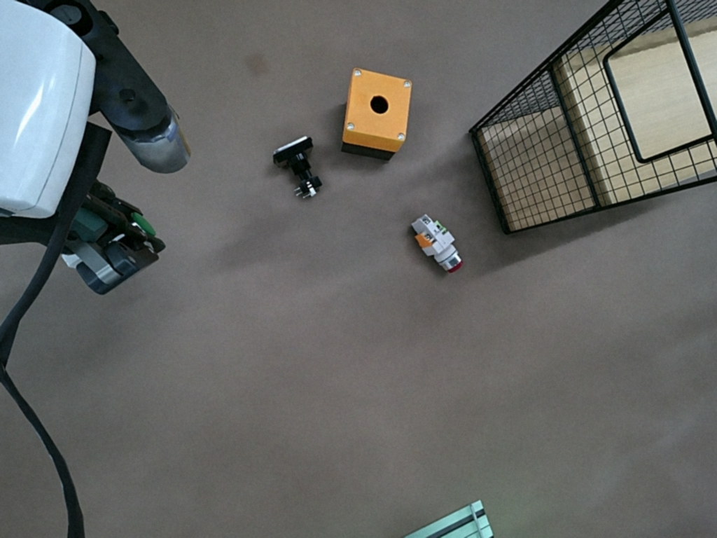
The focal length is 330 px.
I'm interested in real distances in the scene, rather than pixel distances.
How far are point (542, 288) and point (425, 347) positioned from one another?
0.197 metres

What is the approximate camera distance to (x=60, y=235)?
0.145m

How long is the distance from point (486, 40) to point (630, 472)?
26.59 inches

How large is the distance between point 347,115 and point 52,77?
1.009ft

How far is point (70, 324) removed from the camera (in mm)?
375

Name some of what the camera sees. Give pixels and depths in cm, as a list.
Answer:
- push button (444,253): 41.9 cm
- black wire shelf (606,147): 31.4 cm

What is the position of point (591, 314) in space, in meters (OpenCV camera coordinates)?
(0.348, 0.069, 0.487)

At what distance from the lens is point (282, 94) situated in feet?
1.405

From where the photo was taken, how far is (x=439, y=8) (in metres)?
0.472

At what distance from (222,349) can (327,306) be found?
13.8 centimetres

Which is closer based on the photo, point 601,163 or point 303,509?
point 601,163

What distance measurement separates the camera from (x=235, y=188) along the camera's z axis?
41.2 centimetres

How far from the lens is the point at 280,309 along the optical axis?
1.358 feet

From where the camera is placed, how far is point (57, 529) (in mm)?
362

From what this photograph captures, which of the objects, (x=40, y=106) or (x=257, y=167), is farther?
(x=257, y=167)

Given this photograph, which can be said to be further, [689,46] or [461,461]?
[461,461]

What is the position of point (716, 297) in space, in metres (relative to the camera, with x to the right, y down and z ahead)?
(0.579, 0.046, 0.527)

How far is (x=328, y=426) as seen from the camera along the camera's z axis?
0.416 m
